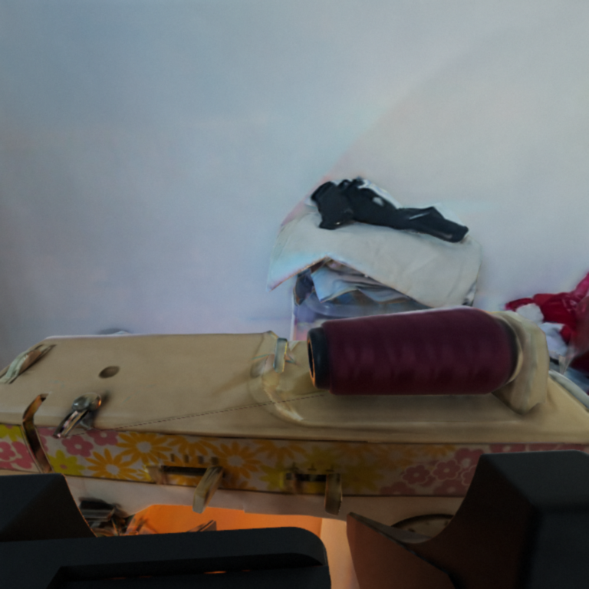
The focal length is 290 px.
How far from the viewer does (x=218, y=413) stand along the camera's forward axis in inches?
5.88

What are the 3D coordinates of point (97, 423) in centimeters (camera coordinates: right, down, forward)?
(-9.9, 6.5, 14.5)

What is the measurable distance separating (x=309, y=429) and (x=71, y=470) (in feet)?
0.434

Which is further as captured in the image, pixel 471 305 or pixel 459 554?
pixel 471 305

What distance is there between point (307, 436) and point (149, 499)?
10.5 cm

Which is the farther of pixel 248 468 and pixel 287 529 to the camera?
pixel 248 468

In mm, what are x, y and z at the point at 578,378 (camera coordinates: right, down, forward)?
(378, 112, 384)

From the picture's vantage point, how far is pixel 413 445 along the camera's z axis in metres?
0.147

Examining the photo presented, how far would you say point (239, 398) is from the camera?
157mm

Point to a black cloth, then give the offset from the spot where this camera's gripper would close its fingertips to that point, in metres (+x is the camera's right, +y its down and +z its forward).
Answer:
(333, 194), offset (0.064, -0.254, 0.296)

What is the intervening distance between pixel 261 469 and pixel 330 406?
0.049m

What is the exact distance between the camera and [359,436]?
0.145m

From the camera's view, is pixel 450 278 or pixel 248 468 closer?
pixel 248 468

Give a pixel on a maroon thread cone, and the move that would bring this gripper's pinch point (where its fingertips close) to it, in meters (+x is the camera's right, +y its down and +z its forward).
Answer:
[422, 344], offset (0.074, -0.078, 0.024)

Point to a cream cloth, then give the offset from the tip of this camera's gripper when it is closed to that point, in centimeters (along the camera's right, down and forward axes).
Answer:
(376,248), offset (10.0, -15.8, 20.3)

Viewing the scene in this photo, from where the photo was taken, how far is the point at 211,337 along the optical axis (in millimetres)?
215

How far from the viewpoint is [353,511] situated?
0.545ft

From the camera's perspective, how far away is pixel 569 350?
430mm

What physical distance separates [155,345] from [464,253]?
1.200 ft

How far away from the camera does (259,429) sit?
0.145 m
